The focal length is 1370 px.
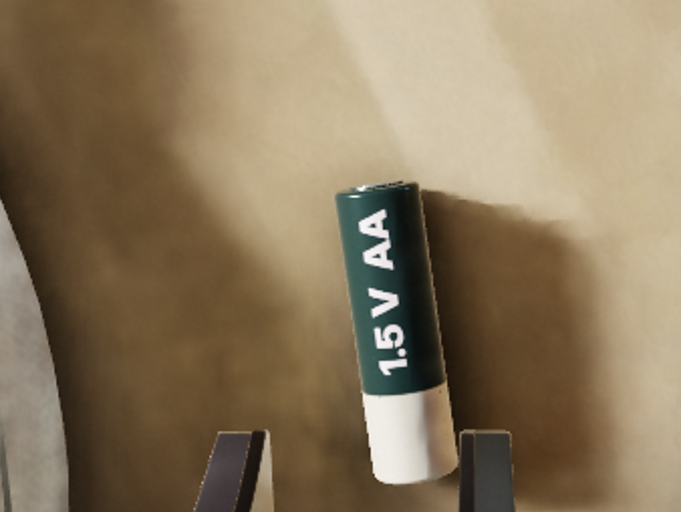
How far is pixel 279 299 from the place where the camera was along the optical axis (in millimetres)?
235

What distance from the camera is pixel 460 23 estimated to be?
231 mm

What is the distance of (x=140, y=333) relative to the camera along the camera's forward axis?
234mm

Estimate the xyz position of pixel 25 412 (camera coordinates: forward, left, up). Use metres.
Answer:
(0.213, 0.048, -0.024)

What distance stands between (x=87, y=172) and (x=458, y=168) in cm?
6.2

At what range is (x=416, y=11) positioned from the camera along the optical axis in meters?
0.230

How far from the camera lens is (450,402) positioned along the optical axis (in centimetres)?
23.8

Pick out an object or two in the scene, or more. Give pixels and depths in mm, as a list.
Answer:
- battery (414, 450): 224 mm

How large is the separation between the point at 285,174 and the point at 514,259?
0.042m

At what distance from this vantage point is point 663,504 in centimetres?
24.2

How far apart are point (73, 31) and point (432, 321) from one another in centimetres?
7.6

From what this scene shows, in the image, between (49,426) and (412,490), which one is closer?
(49,426)

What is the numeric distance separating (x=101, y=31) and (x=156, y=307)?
4.7 cm

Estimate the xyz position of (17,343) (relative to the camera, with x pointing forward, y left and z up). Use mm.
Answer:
(212, 49, -13)

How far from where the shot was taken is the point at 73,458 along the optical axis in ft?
0.775

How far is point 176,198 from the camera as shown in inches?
9.13
